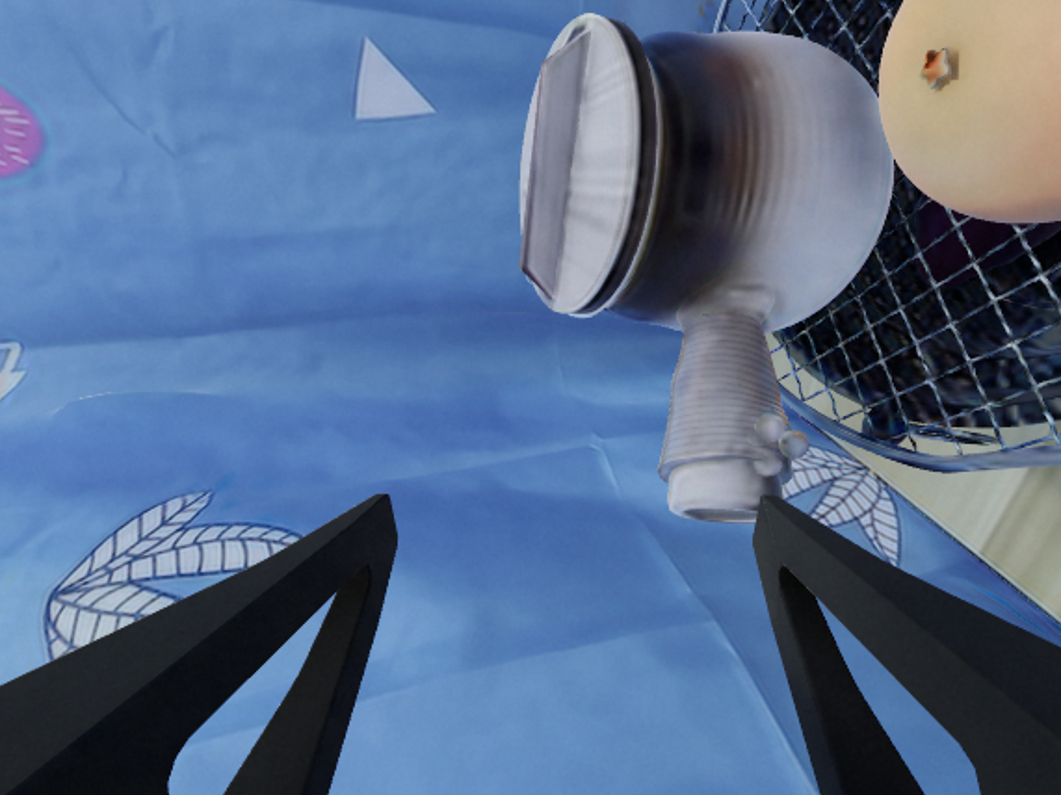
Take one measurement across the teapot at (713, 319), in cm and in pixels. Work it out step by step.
Physical size ≈ 15.8 cm
Edges: (667, 501), (787, 35)
Apparent size = √((787 - 667)² + (501 - 35)²) = 481 px
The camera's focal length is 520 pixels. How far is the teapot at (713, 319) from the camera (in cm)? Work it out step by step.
Distance from the camera = focal length × physical size / apparent size = 520 × 15.8 / 481 = 17.1 cm
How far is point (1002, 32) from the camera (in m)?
0.098
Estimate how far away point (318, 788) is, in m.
0.085
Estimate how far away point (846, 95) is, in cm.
16.9
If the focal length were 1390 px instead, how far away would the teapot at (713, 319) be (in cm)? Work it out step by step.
Distance from the camera = focal length × physical size / apparent size = 1390 × 15.8 / 481 = 45.7 cm
